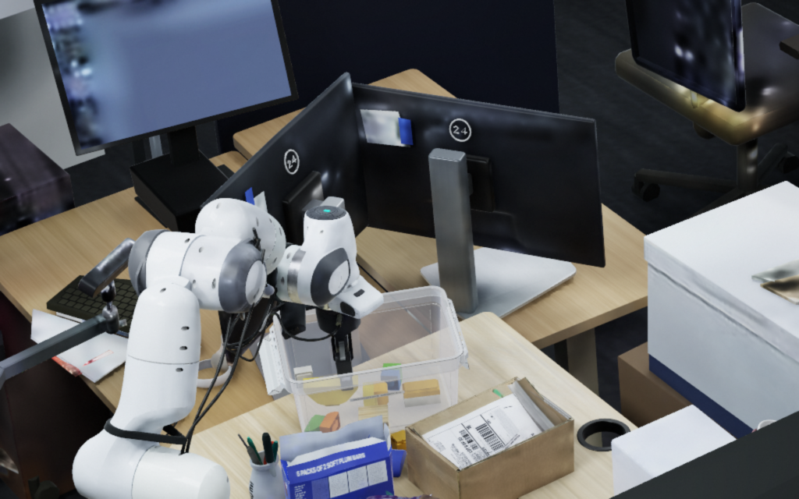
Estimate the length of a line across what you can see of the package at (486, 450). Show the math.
Physical size ≈ 28.7 cm
Endpoints: (413, 484), (568, 414)
Size in the image = √((568 - 413)² + (484 - 414)²) = 170 px
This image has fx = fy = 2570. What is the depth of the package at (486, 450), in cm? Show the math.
Distance from the camera = focal length × physical size / size in the image = 2570 × 28.7 / 170 = 433.9 cm
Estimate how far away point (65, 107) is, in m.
5.27
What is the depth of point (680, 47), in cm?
600.5
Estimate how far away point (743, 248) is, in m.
4.64
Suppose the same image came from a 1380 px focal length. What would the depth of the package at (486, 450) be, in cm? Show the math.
Distance from the camera = focal length × physical size / size in the image = 1380 × 28.7 / 170 = 233.0 cm
